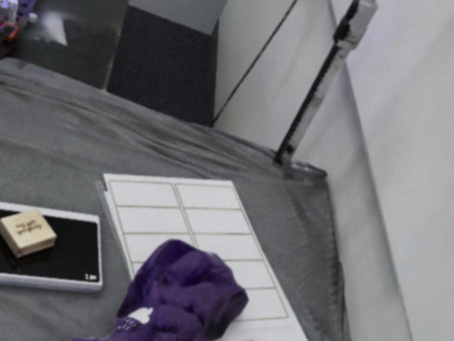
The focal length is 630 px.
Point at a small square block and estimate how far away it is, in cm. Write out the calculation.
Position in the image: (32, 228)
Endpoints: (5, 239), (49, 225)
Apparent size = sqrt((49 - 5)**2 + (239 - 225)**2) = 46 px
Physical size ~ 5.4 cm
Distance = focal length * physical size / apparent size = 630 * 5.4 / 46 = 74.0 cm
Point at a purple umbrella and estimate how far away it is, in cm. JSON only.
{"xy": [150, 329], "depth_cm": 71.4}
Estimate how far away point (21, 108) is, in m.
0.968
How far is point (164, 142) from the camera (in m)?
1.046
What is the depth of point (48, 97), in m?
1.000
